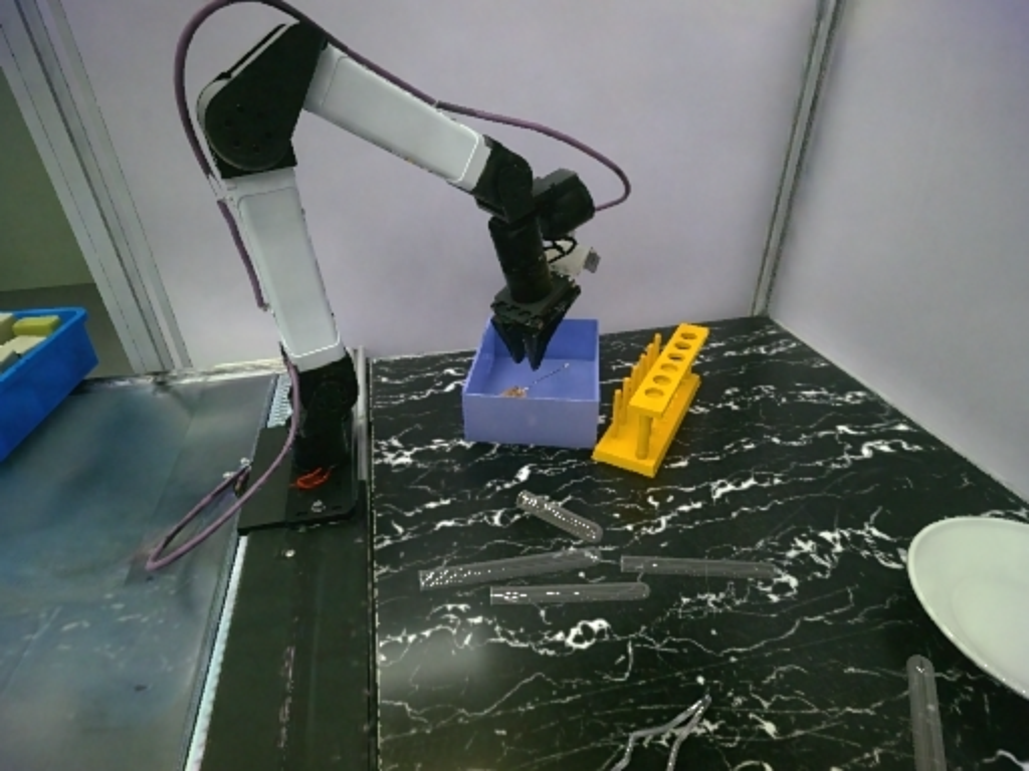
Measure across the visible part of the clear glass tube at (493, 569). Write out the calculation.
Actual size ≈ 17.4 cm
Endpoints: (420, 580), (600, 555)
Size in pixels = √((600 − 420)² + (580 − 555)²) = 182 px
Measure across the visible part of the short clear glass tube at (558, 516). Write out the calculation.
Actual size ≈ 10.0 cm
Endpoints: (518, 497), (602, 537)
Size in pixels = √((602 − 518)² + (537 − 497)²) = 93 px
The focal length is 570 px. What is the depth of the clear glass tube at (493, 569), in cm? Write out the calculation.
Depth = focal length × actual size / size in pixels = 570 × 17.4 / 182 = 54.5 cm
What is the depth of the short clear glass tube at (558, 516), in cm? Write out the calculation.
Depth = focal length × actual size / size in pixels = 570 × 10.0 / 93 = 61.3 cm
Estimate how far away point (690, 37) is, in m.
0.82
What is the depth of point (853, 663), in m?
0.48
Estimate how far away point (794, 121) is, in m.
0.91
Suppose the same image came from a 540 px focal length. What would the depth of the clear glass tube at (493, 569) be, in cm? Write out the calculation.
Depth = focal length × actual size / size in pixels = 540 × 17.4 / 182 = 51.6 cm
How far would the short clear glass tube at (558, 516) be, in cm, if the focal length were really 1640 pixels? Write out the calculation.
Depth = focal length × actual size / size in pixels = 1640 × 10.0 / 93 = 176.3 cm
